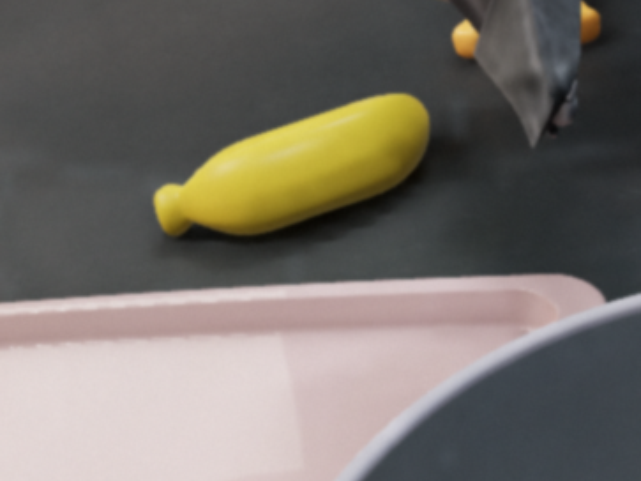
Question: Any idea how far the spot at pixel (354, 243) is from the yellow banana near (354, 172)?
Answer: 0.9 inches

Question: Compute the depth of the yellow banana near (354, 172) in camera coordinates.
[A] 15.8 inches
[B] 27.3 inches
[C] 81.3 inches
[D] 47.1 inches
Answer: A

Question: Give me the depth of the spot at pixel (311, 405).
[A] 29.1 inches
[B] 13.3 inches
Answer: B

Question: What is the true 3D distance from the spot at pixel (311, 405) to the spot at pixel (633, 273)?
[A] 3.9 inches
[B] 2.1 inches
Answer: A

